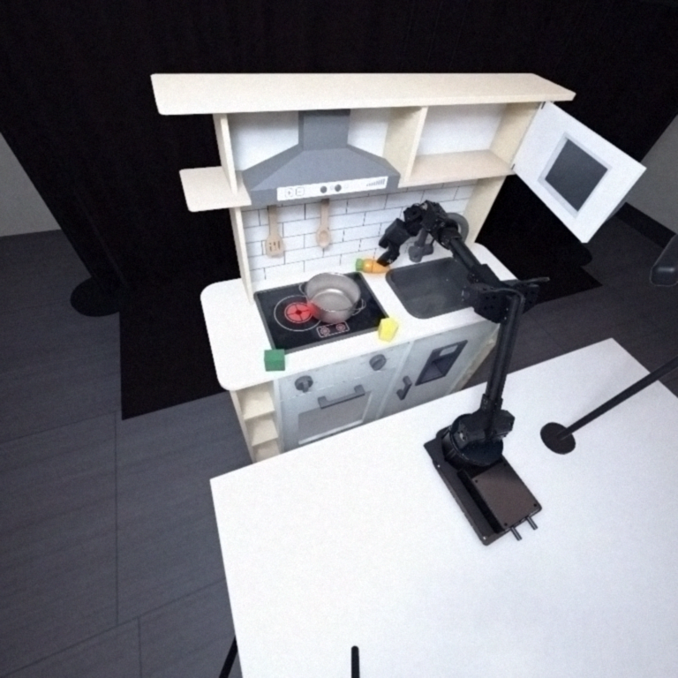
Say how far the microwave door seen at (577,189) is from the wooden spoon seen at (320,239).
Best guess: 0.48 metres.
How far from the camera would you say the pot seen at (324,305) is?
0.77 metres from the camera.
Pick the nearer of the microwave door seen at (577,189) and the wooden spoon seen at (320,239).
The microwave door is nearer the lens.
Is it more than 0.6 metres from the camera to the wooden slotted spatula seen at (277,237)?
yep
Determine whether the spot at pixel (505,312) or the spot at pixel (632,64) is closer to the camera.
It's the spot at pixel (505,312).
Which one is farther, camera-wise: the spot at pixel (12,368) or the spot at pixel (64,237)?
The spot at pixel (64,237) is deeper.
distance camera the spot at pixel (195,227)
Maybe 1.38 metres.
